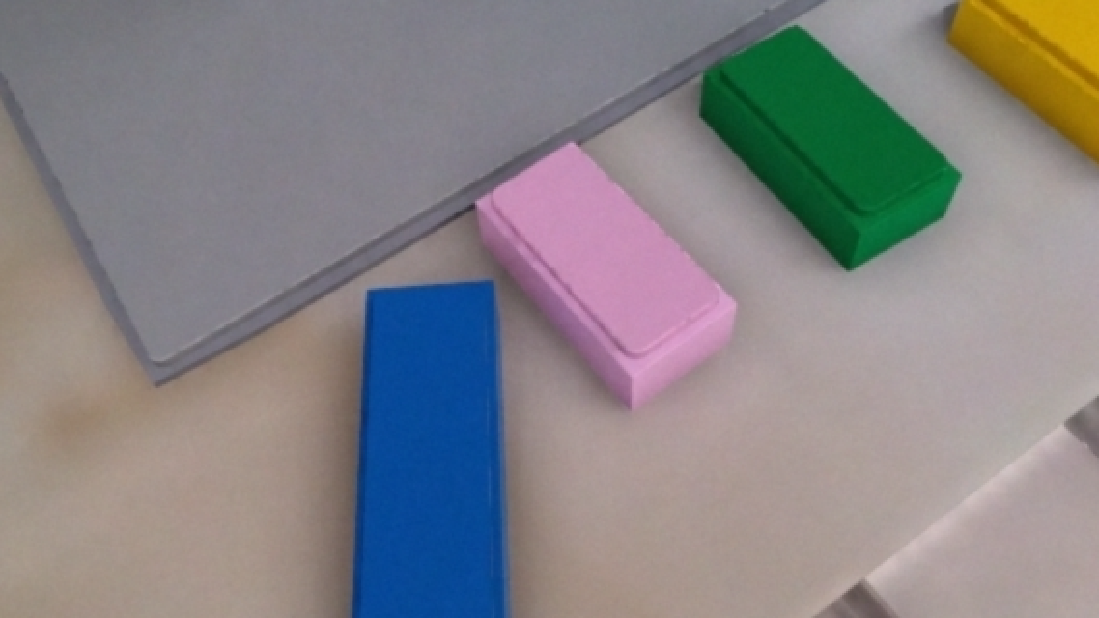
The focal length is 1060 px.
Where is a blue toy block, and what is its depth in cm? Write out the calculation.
Pixel: (410, 501)
Edges: (357, 500), (505, 500)
Size in pixels = 505 - 357 = 148 px
True size ≈ 1.6 cm
Distance = focal length * true size / size in pixels = 1060 * 1.6 / 148 = 11.5 cm
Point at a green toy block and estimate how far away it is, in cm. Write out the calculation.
Pixel: (833, 149)
Edges: (741, 51), (914, 233)
Size in pixels = sqrt((914 - 741)^2 + (233 - 51)^2) = 251 px
True size ≈ 3.3 cm
Distance = focal length * true size / size in pixels = 1060 * 3.3 / 251 = 13.9 cm
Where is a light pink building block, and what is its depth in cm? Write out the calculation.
Pixel: (619, 298)
Edges: (521, 171), (693, 368)
Size in pixels = sqrt((693 - 521)^2 + (368 - 171)^2) = 262 px
True size ≈ 3.3 cm
Distance = focal length * true size / size in pixels = 1060 * 3.3 / 262 = 13.4 cm
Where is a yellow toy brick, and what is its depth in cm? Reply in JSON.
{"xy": [1098, 91], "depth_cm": 13.6}
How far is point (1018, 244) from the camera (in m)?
0.135
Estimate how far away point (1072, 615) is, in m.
0.111
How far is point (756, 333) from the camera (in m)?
0.133
